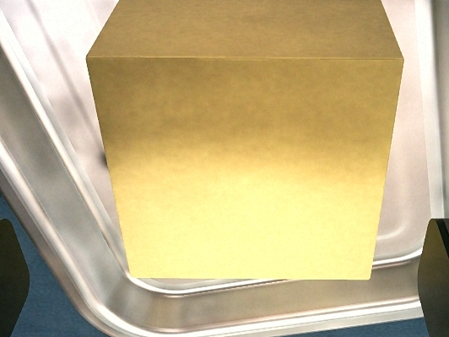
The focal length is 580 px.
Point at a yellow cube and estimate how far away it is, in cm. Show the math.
Position in the image: (275, 175)
Opposite edges: (102, 139), (391, 139)
Span in the image = 391 - 102 = 289 px
Real span ≈ 6.9 cm
Distance from the camera = focal length × real span / span in the image = 580 × 6.9 / 289 = 13.8 cm
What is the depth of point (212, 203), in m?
0.149
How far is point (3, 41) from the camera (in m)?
0.199
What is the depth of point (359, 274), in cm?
16.4
